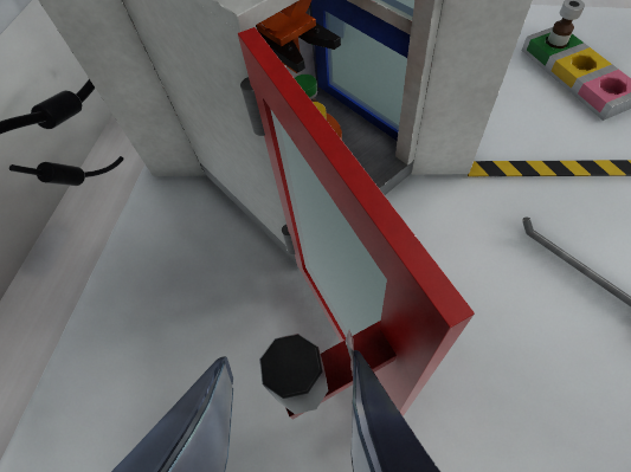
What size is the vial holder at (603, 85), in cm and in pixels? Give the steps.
Real span ≈ 10.3 cm
Edge pixels: (532, 34), (629, 109)
Span in pixels = √((629 - 532)² + (109 - 34)²) = 123 px
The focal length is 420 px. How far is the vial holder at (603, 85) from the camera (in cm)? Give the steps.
Distance from the camera = focal length × real span / span in pixels = 420 × 10.3 / 123 = 35.2 cm
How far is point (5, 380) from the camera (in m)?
0.310
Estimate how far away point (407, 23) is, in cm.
22.8
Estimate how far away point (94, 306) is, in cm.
27.3
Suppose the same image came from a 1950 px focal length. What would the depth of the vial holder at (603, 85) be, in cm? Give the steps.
Distance from the camera = focal length × real span / span in pixels = 1950 × 10.3 / 123 = 163.3 cm
